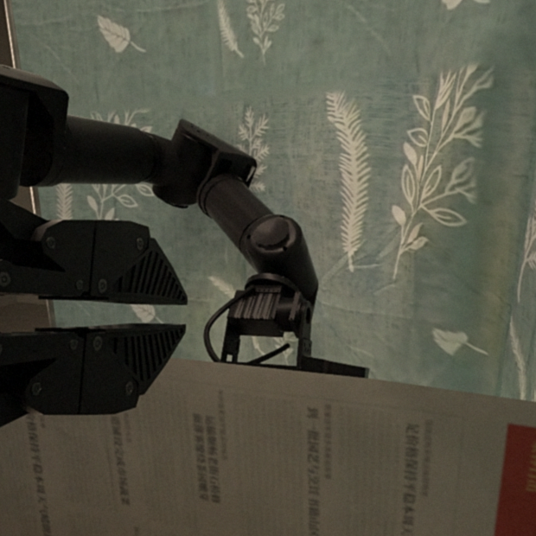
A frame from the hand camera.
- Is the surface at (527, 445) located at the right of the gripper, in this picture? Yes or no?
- Yes.
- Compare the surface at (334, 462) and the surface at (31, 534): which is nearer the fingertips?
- The surface at (334, 462).
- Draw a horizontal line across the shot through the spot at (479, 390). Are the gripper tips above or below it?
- Above.
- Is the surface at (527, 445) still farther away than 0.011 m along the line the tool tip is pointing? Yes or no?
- Yes.
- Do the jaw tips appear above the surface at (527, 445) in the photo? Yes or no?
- Yes.
